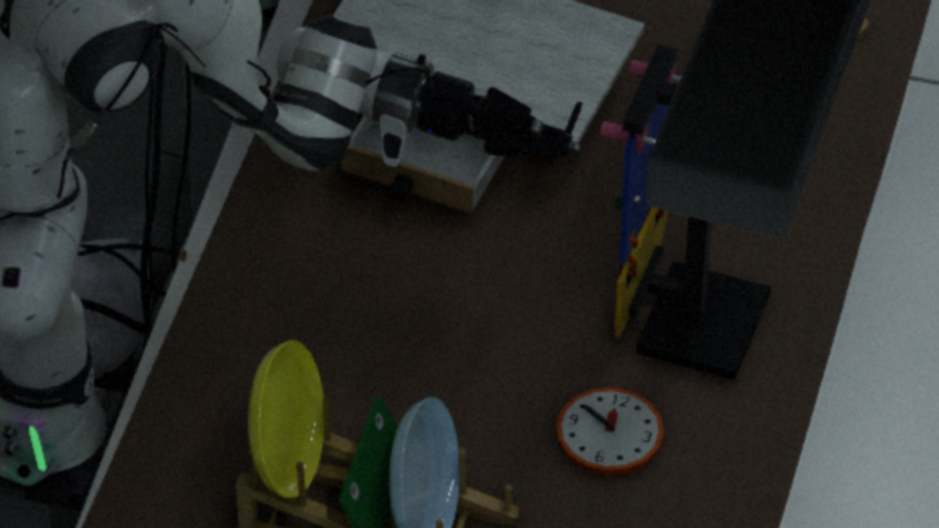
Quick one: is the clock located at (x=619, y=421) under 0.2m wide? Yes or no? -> Yes
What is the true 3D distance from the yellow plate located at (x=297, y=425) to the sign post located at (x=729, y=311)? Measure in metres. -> roughly 0.60m
